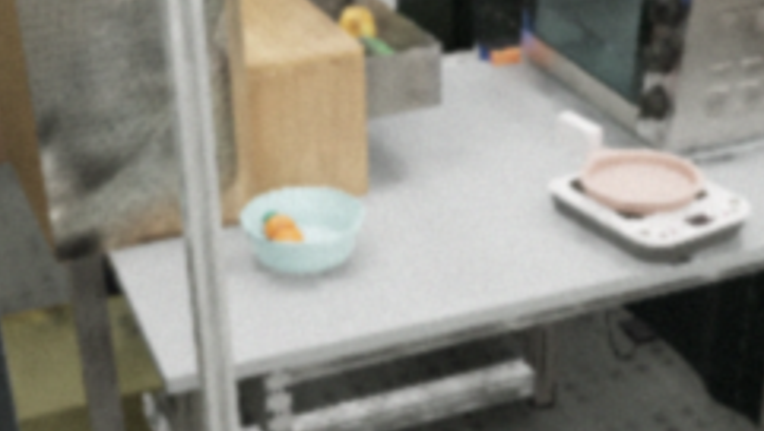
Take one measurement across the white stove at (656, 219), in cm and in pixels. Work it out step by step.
True size ≈ 19.2 cm
Edges: (561, 213), (744, 226)
Size in the image = √((744 − 561)² + (226 − 213)²) = 183 px
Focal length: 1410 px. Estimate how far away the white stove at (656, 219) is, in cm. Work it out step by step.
Distance = focal length × true size ÷ size in the image = 1410 × 19.2 ÷ 183 = 147.9 cm
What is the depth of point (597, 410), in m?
2.71
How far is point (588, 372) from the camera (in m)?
2.82
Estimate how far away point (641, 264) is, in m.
1.45
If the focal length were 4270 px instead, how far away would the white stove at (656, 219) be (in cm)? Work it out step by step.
Distance = focal length × true size ÷ size in the image = 4270 × 19.2 ÷ 183 = 448.0 cm
